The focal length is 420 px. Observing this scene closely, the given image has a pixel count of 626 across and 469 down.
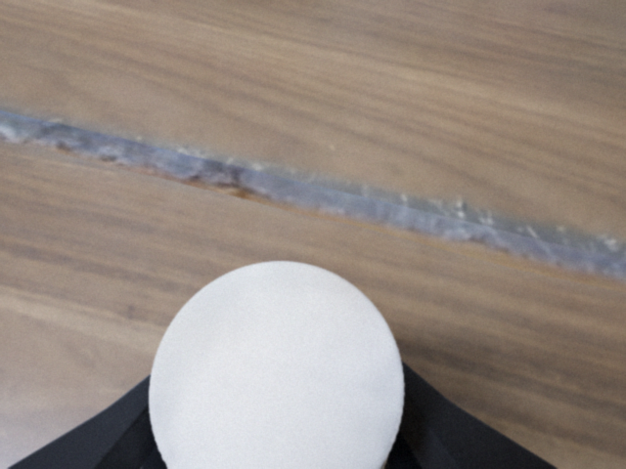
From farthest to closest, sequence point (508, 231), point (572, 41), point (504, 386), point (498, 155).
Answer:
1. point (572, 41)
2. point (498, 155)
3. point (508, 231)
4. point (504, 386)

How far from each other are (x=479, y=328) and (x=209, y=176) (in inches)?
5.03

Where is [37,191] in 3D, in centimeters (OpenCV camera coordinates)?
(-11.8, -1.9, 18.2)

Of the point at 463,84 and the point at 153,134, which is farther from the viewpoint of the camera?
the point at 463,84

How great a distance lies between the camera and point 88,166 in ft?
0.62

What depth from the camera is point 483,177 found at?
0.632 ft

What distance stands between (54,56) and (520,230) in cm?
24.7

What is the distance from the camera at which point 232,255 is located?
0.17 meters

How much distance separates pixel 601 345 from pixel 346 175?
119 mm

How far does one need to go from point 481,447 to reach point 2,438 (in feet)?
0.48

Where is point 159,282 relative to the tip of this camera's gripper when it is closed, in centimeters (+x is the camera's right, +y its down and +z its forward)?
(-5.1, -1.6, 5.1)

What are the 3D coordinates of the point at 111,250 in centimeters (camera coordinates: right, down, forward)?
(-8.1, 0.6, 16.9)

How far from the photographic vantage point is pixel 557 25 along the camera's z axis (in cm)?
25.0

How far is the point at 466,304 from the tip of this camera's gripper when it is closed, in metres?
0.08

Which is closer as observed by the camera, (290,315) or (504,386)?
(290,315)

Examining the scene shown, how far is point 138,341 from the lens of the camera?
0.15 meters

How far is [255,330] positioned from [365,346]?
0.66 inches

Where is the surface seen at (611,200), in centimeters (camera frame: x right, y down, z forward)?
(13.3, -1.5, 18.8)

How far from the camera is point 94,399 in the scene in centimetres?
14.1

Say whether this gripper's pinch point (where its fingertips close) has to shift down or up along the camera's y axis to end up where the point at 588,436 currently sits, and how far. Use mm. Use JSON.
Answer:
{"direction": "down", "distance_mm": 33}

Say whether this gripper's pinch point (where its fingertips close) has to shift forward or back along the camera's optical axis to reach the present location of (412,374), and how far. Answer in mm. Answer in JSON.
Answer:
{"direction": "back", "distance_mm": 22}

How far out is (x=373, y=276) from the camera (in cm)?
16.7

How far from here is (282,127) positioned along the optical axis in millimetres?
204

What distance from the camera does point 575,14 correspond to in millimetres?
256

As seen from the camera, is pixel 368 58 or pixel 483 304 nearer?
pixel 483 304

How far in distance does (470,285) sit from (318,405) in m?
0.12

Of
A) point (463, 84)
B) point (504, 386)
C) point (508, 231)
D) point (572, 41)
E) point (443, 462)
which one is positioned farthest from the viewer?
point (572, 41)
